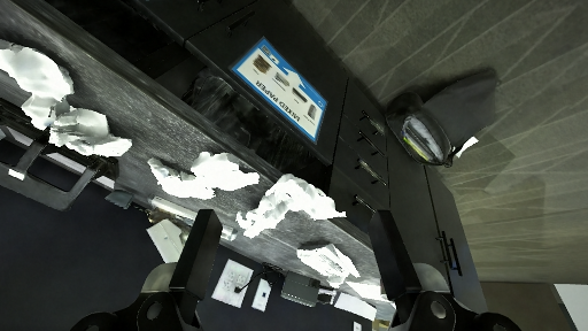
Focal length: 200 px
The drawer at (348, 162) has a depth from the camera of 645 mm.
Measured in 3D, the distance from the bag at (439, 117) to the drawer at (348, 162) is 616 mm.
By my estimate, the mixed paper sign at (303, 90) is 629 mm from the camera.
Relative to the camera, the surface at (226, 248) sits at a depth of 890 mm.
Looking through the camera, the crumpled white paper at (17, 63) is about 262 mm away.
